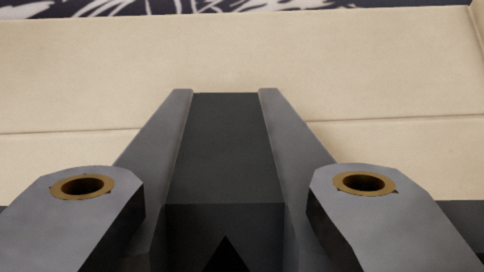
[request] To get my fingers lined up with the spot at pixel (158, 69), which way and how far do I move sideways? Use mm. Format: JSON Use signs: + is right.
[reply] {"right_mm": -19}
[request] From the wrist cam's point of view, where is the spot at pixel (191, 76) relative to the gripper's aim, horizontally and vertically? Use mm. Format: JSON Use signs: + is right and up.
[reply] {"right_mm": -10, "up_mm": 7}
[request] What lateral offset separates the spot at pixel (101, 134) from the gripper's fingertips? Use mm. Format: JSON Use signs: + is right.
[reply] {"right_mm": -33}
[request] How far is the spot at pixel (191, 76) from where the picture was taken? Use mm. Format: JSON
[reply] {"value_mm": 141}
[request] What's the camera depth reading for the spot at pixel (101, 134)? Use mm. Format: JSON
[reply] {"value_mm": 133}
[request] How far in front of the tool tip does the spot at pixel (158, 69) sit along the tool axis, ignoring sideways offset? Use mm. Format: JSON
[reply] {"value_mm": 40}
